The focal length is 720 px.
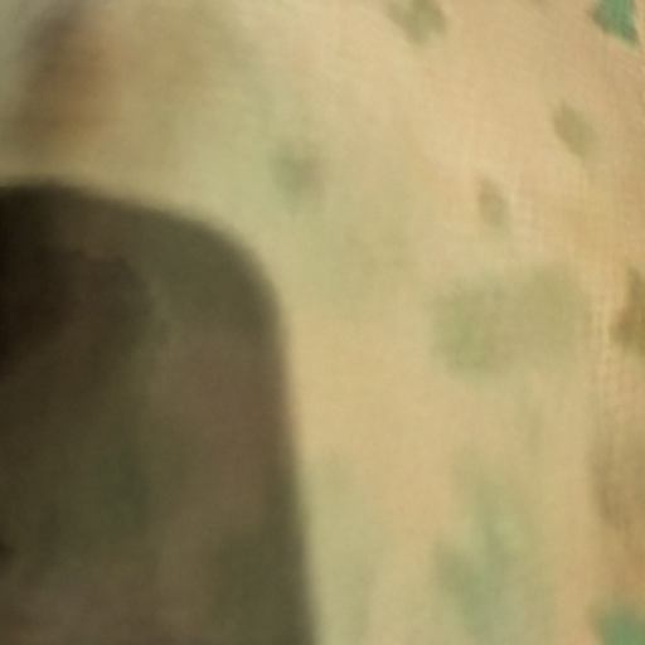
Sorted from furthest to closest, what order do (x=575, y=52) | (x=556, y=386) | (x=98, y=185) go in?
(x=575, y=52), (x=556, y=386), (x=98, y=185)

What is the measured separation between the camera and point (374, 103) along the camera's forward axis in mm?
85

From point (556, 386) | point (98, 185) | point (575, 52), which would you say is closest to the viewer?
point (98, 185)

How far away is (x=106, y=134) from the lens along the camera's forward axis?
64mm

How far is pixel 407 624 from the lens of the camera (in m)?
0.067

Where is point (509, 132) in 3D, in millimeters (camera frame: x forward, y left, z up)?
(100, -26, 26)

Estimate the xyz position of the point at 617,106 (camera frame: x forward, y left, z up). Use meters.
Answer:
(0.120, -0.049, 0.036)

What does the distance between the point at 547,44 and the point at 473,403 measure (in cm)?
6.4

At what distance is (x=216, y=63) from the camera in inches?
2.87

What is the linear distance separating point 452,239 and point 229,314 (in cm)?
3.3

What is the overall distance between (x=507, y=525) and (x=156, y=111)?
56 millimetres

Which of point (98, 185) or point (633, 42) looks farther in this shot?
point (633, 42)

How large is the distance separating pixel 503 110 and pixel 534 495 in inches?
2.08

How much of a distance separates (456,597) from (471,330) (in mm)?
29

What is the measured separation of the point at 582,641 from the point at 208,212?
0.203 feet

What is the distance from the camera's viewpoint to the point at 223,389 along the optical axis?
0.207 ft

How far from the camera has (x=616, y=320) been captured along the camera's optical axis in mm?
102

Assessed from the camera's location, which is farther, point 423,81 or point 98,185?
point 423,81

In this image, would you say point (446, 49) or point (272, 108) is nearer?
point (272, 108)

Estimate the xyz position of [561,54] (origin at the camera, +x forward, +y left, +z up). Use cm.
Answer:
(11.4, -3.8, 4.3)

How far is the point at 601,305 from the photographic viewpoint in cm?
10.1

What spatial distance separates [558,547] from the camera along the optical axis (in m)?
0.082

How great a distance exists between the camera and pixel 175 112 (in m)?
0.068
